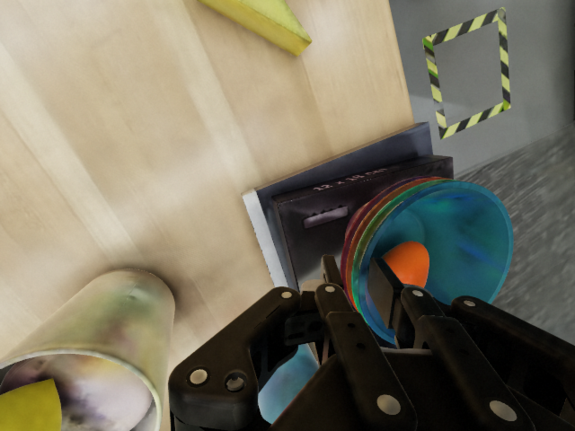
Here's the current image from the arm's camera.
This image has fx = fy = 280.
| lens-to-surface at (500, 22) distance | 1.391 m. |
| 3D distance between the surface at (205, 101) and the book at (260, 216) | 0.111 m. |
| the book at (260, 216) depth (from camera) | 0.260 m. |
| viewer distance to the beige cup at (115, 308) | 0.191 m. |
